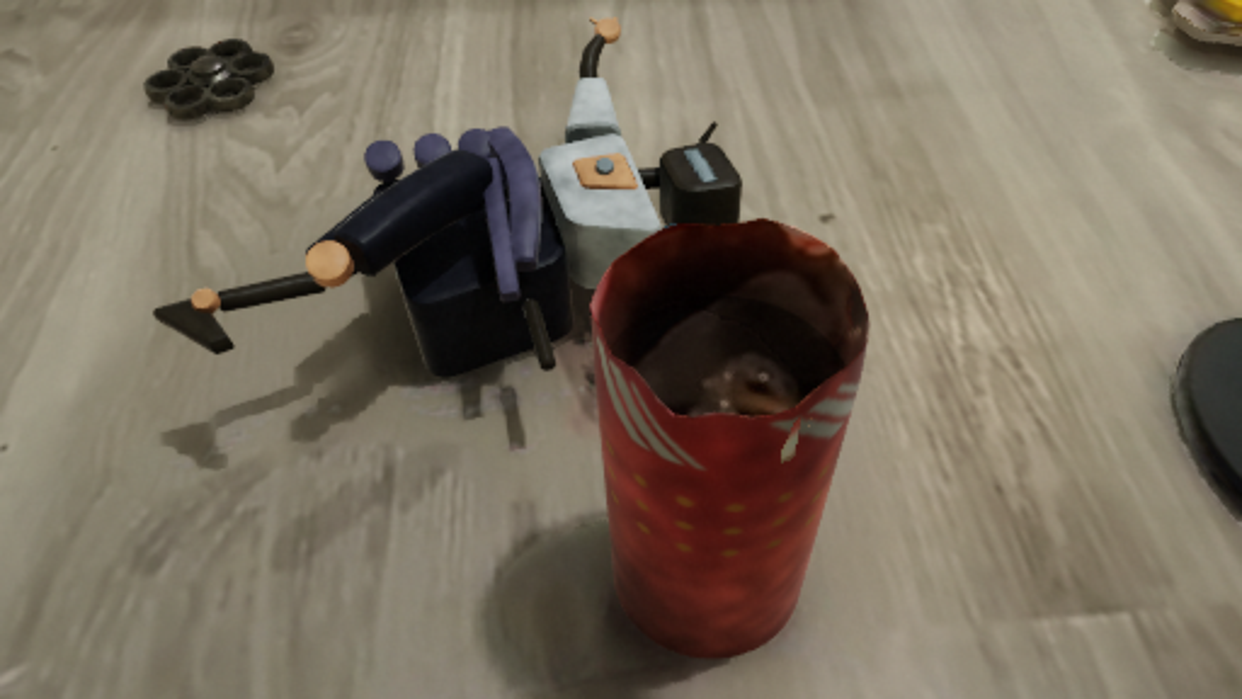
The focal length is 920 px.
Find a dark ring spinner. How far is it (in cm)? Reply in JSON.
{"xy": [207, 88], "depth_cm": 46.7}
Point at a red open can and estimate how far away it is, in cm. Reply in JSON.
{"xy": [738, 428], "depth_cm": 17.8}
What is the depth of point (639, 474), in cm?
20.5
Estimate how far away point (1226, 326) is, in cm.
34.1
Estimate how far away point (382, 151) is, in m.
0.349
